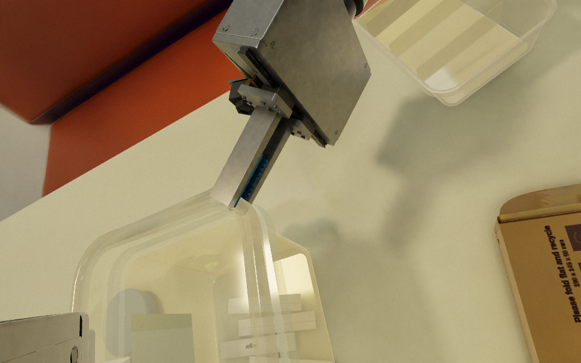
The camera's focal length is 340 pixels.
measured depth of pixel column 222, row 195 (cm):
25.7
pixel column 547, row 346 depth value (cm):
24.5
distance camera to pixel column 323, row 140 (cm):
32.2
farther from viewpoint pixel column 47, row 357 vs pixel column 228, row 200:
pixel column 228, row 200
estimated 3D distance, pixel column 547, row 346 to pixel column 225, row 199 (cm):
25.8
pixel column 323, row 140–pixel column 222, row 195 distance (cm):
11.6
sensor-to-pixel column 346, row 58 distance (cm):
28.8
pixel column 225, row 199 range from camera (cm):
25.4
